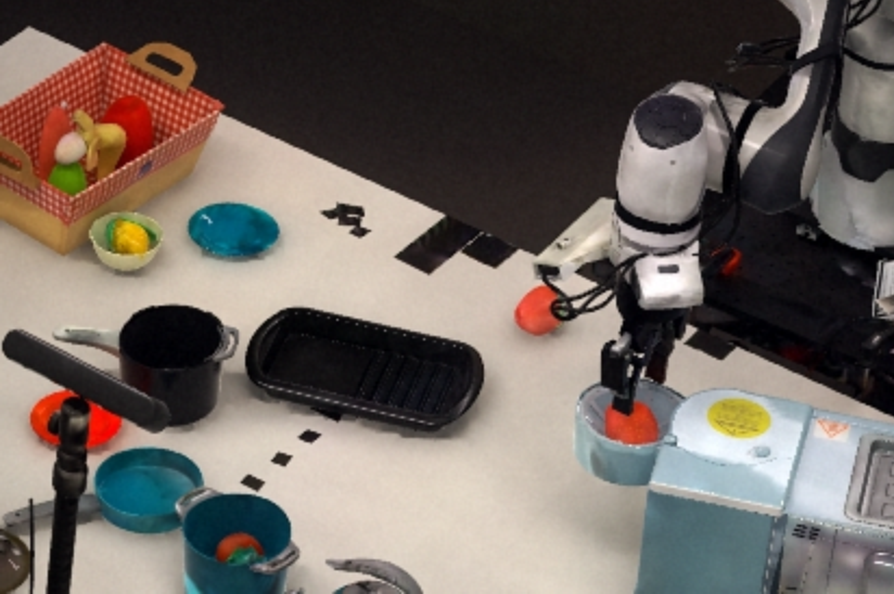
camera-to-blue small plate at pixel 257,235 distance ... 4.99 m
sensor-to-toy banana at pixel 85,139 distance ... 4.93 m
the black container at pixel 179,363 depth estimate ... 4.78 m
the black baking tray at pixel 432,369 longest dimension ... 0.26 m
